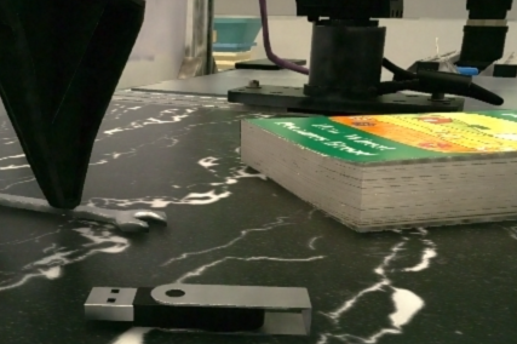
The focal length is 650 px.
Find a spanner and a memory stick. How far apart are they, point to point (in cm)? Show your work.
Spanner: pixel (139, 217), depth: about 25.2 cm
Memory stick: pixel (212, 301), depth: about 16.5 cm
Difference in the image plane: about 3.7 cm
Depth difference = 25.2 - 16.5 = 8.7 cm
Straight-line distance = sqrt(difference in the image plane^2 + depth difference^2) = sqrt(3.7^2 + 8.7^2) = 9.5 cm
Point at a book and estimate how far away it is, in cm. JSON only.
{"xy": [513, 156], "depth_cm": 25.8}
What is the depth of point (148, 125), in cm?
47.7
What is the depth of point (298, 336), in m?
0.17
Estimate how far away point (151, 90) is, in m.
0.72
